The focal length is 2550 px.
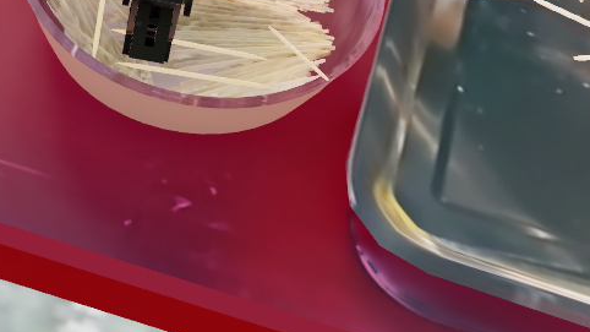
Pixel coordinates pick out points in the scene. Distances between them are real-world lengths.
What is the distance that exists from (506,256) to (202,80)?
137mm

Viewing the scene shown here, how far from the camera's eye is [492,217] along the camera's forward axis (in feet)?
3.236

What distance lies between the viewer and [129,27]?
0.959 meters

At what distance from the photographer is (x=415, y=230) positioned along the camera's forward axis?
0.969 m

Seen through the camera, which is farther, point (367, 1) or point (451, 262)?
point (367, 1)

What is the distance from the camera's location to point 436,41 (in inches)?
41.12

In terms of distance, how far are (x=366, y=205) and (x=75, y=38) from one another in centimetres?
13.6

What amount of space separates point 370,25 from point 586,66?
10.8cm

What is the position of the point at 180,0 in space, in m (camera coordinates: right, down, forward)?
(-0.041, -0.060, 0.922)

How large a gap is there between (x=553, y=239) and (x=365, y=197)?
78 mm

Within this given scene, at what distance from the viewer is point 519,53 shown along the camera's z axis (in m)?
1.049

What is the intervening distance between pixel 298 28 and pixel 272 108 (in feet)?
0.206

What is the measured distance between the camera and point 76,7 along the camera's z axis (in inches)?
39.67

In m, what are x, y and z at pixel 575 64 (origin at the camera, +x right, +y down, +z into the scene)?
(0.115, -0.042, 1.051)

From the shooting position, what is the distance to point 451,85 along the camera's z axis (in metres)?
1.029

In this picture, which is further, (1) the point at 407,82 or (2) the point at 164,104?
(1) the point at 407,82

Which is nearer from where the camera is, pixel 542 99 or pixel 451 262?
pixel 451 262

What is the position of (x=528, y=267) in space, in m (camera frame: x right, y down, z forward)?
(0.089, 0.039, 0.973)

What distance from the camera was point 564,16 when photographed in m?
1.068

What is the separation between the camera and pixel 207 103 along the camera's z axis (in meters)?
0.952

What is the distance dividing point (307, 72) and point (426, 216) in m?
0.078
